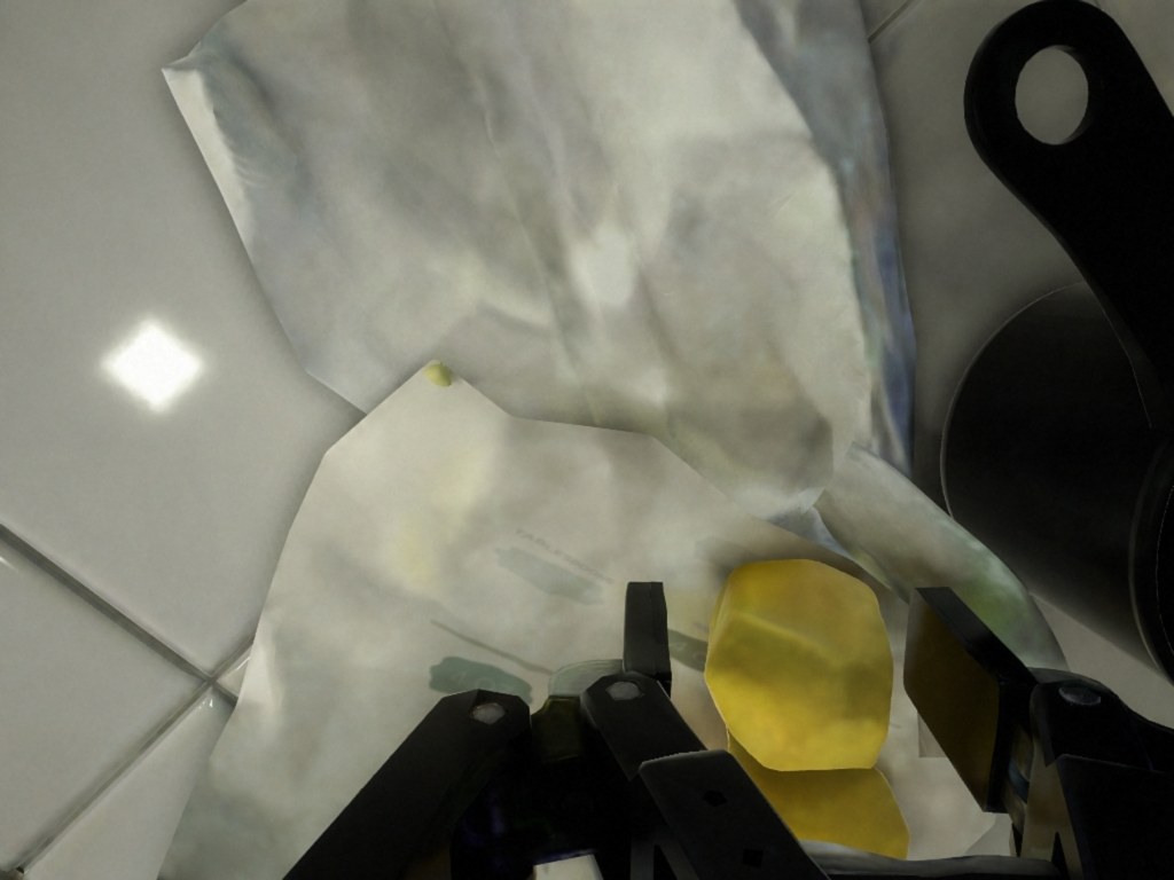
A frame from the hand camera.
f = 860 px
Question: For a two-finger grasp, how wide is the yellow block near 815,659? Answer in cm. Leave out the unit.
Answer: 3.5

